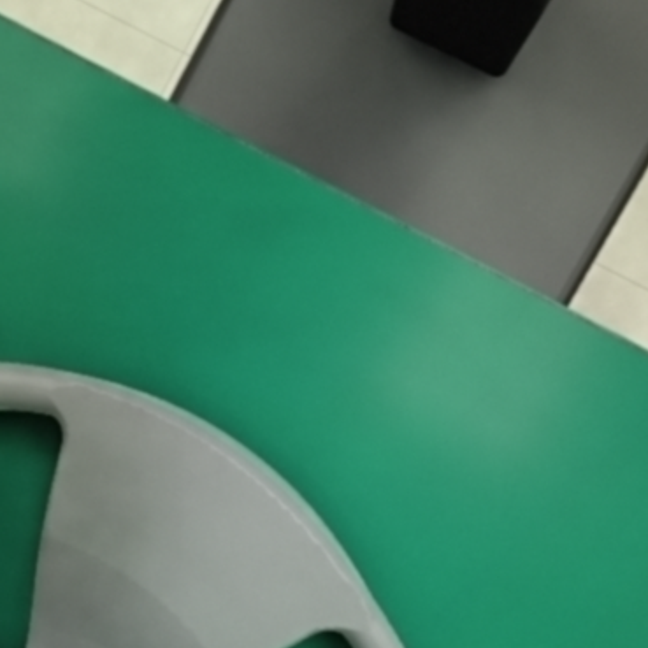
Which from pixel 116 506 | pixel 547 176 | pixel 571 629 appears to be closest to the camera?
pixel 116 506

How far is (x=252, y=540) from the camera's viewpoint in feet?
0.587

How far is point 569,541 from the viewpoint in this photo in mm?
223

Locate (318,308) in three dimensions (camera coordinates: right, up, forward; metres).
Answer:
(-0.003, 0.005, 0.229)

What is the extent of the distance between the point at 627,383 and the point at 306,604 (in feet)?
0.434

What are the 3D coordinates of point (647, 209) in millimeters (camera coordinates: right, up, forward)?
(502, 171, 1133)

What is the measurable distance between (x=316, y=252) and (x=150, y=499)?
10.4 cm

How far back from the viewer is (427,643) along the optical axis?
0.216m

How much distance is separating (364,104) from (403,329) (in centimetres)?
68.4

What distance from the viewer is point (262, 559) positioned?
0.178 m

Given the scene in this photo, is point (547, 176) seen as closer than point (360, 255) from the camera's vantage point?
No

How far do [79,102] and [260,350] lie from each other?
0.112 meters

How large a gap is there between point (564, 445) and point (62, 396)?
0.166m

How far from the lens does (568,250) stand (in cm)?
84.5

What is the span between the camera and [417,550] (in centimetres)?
22.0

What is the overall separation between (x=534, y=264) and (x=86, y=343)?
707mm

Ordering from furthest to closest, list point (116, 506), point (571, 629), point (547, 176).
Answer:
point (547, 176) > point (571, 629) > point (116, 506)

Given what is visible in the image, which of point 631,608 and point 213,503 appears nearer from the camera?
point 213,503

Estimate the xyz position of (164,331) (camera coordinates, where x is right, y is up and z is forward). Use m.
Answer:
(-0.058, -0.003, 0.226)

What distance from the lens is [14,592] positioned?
211 millimetres

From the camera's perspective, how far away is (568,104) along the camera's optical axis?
86.8 cm

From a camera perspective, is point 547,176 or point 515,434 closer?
point 515,434

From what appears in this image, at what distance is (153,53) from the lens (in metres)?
1.134
